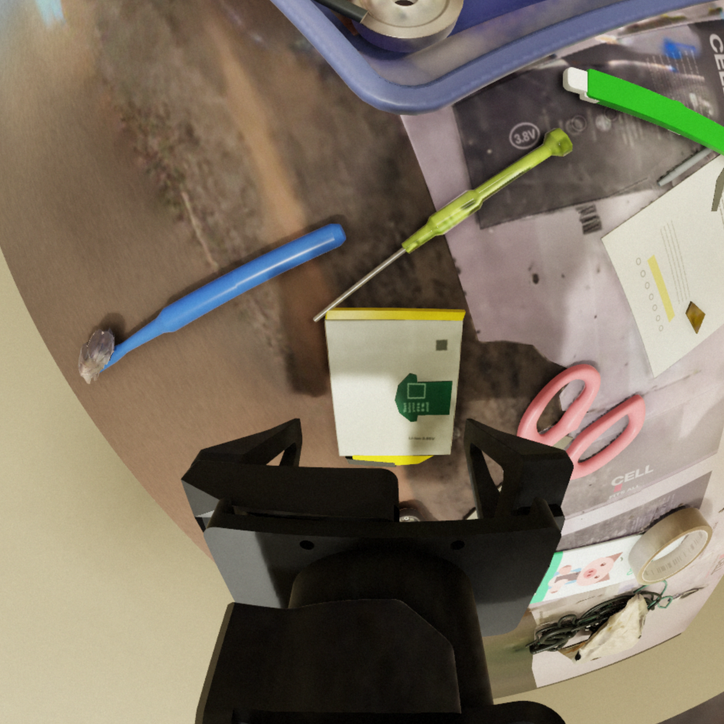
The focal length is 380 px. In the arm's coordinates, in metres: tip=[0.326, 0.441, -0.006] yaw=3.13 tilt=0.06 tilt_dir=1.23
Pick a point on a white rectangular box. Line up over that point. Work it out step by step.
White rectangular box: at (378, 418)
Where the gripper would land: (383, 408)
Offset right in the image ≈ -0.003 m
Offset up in the image ≈ -0.007 m
Image right, in the arm's axes = (cos(yaw), sin(yaw)) = (cos(3.13), sin(3.13)) = (-1.000, 0.012)
Image up, in the arm's axes = (-sin(yaw), cos(yaw)) = (-0.012, -1.000)
Move = offset right × image right + offset up × image up = -0.003 × (-1.000, 0.012) + (-0.007) × (-0.012, -1.000) = (0.003, 0.007) m
Goal = tip + move = (0.326, 0.441) + (0.003, 0.007) = (0.329, 0.448) m
Distance to move = √(0.003² + 0.007²) = 0.008 m
Lined up before moving (within 0.02 m)? 0.008 < 0.02, so yes
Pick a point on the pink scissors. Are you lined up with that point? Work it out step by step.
Pink scissors: at (568, 422)
Where the gripper would land: (383, 408)
Offset right in the image ≈ 0.115 m
Offset up in the image ≈ -0.010 m
Image right, in the arm's axes = (cos(yaw), sin(yaw)) = (cos(3.13), sin(3.13)) = (-1.000, 0.012)
Image up, in the arm's axes = (-sin(yaw), cos(yaw)) = (-0.012, -1.000)
Move = offset right × image right + offset up × image up = 0.115 × (-1.000, 0.012) + (-0.010) × (-0.012, -1.000) = (-0.115, 0.011) m
Goal = tip + move = (0.326, 0.441) + (-0.115, 0.011) = (0.211, 0.452) m
Distance to move = √((-0.115)² + 0.011²) = 0.116 m
Lined up (within 0.02 m)? 0.116 ≥ 0.02, so no
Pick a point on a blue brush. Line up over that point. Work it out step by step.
Blue brush: at (103, 354)
Where the gripper would land: (383, 408)
Offset right in the image ≈ -0.169 m
Offset up in the image ≈ 0.042 m
Image right, in the arm's axes = (cos(yaw), sin(yaw)) = (cos(3.13), sin(3.13)) = (-1.000, 0.012)
Image up, in the arm's axes = (-sin(yaw), cos(yaw)) = (-0.012, -1.000)
Move = offset right × image right + offset up × image up = -0.169 × (-1.000, 0.012) + 0.042 × (-0.012, -1.000) = (0.168, -0.044) m
Goal = tip + move = (0.326, 0.441) + (0.168, -0.044) = (0.494, 0.397) m
Distance to move = √(0.168² + (-0.044)²) = 0.174 m
Lined up before moving (within 0.02 m)? 0.174 ≥ 0.02, so no
